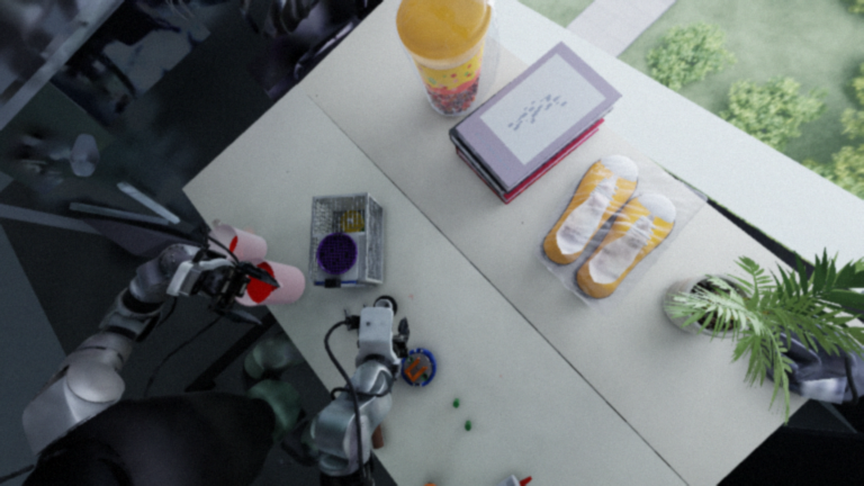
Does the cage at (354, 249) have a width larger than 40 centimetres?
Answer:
No.
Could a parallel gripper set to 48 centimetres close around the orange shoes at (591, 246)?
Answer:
Yes.
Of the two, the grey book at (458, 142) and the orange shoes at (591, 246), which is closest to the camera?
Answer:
The orange shoes.
